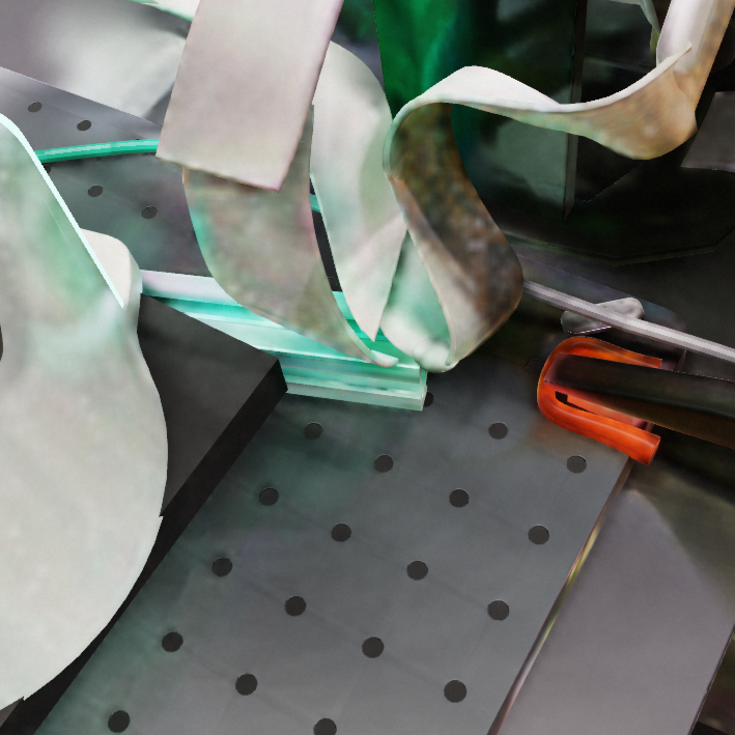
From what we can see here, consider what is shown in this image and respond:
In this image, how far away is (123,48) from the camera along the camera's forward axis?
48.0 centimetres

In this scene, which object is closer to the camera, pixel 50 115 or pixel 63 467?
pixel 63 467

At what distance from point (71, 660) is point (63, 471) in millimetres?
53

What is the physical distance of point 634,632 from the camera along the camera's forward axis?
32.1 centimetres

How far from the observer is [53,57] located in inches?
18.97

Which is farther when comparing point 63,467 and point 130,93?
point 130,93

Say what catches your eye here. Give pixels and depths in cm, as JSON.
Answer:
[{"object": "white headset", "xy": [408, 182], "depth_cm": 29.5}]

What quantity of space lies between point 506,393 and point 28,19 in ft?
0.949

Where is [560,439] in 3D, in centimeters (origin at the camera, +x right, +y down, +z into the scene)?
(5.7, 2.1, 34.2)

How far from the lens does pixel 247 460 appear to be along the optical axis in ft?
1.147

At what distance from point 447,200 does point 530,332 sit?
0.070 metres

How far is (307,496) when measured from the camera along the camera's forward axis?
0.341 m

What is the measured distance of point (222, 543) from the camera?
33.5 centimetres

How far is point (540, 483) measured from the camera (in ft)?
1.098

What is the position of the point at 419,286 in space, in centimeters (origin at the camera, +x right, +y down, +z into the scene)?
(1.5, -2.4, 34.2)

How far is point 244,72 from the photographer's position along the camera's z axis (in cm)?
24.4

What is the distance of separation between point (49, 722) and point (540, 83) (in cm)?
24.0

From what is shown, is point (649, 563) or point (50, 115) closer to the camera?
point (649, 563)
